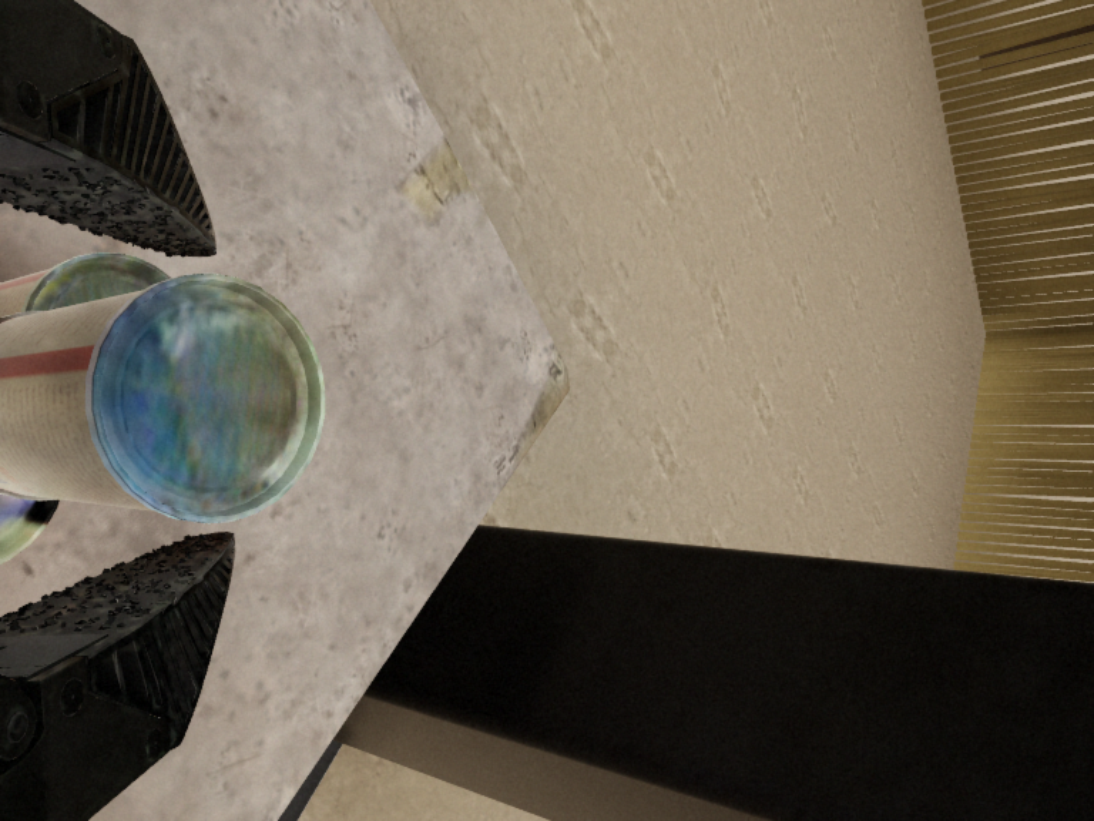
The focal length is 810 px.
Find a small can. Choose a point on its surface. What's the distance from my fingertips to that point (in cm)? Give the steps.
Where the fingertips would meet: pixel (218, 395), depth: about 19.7 cm
Small can: pixel (110, 424), depth: about 15.2 cm
Forward = object depth - fingertip depth = 15.2 - 19.7 = -4.5 cm
Right of the fingertips: about -0.2 cm
Down from the fingertips: about 0.6 cm
Distance = sqrt(forward^2 + right^2 + down^2) = sqrt((-4.5)^2 + (-0.2)^2 + 0.6^2) = 4.5 cm
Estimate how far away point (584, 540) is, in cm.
55.9
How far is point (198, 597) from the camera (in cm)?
16.2
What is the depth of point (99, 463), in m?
0.155
